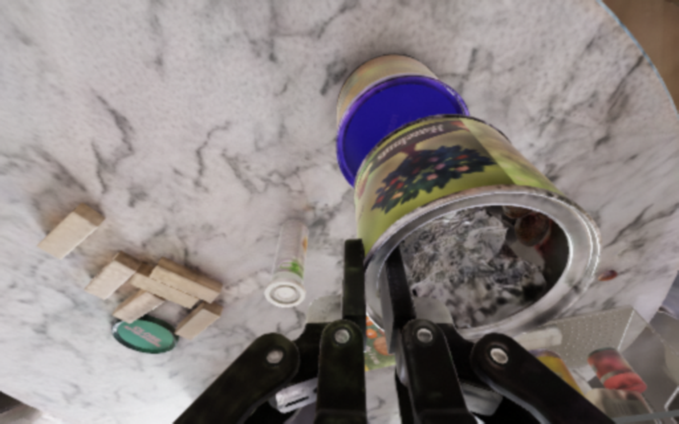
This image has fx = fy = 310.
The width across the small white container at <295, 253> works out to 3 cm.
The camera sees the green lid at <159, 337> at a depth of 44 cm.
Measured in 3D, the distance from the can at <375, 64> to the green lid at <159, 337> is 45 cm.
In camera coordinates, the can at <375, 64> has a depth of 22 cm.
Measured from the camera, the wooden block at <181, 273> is 35 cm away.
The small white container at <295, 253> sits 28 cm from the camera.
